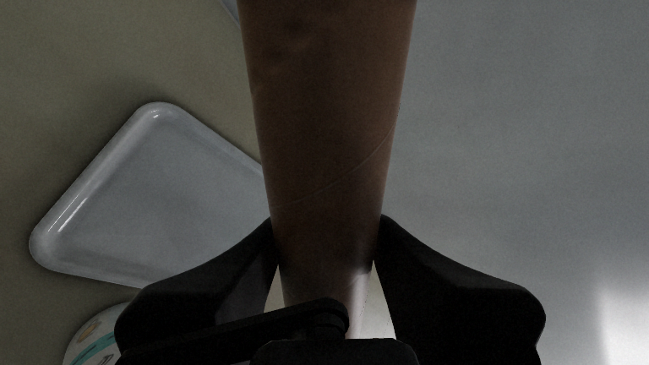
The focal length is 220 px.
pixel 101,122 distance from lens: 23.3 cm
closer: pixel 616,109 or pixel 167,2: Pixel 616,109
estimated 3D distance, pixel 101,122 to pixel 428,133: 39.0 cm
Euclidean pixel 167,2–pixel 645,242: 67.9 cm
